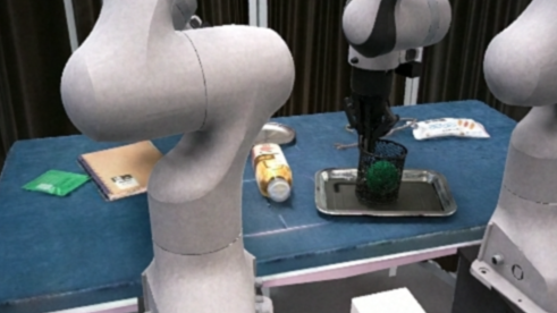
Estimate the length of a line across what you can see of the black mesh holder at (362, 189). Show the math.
True span ≈ 8.2 cm
Edge pixels: (357, 169), (402, 174)
Span in pixels = √((402 - 357)² + (174 - 169)²) = 45 px
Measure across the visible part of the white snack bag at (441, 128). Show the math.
True span ≈ 17.0 cm
Edge pixels: (415, 129), (484, 127)
Span in pixels = √((484 - 415)² + (129 - 127)²) = 69 px
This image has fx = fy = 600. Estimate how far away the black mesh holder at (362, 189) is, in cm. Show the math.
Depth = focal length × true span / span in pixels = 600 × 8.2 / 45 = 109.3 cm
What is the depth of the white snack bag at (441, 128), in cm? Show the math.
Depth = focal length × true span / span in pixels = 600 × 17.0 / 69 = 147.8 cm
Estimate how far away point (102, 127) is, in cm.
59.0
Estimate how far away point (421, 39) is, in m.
0.92
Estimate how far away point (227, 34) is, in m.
0.65
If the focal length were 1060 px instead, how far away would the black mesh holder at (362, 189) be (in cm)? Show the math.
Depth = focal length × true span / span in pixels = 1060 × 8.2 / 45 = 193.2 cm
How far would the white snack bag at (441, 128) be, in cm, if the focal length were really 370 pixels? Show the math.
Depth = focal length × true span / span in pixels = 370 × 17.0 / 69 = 91.2 cm
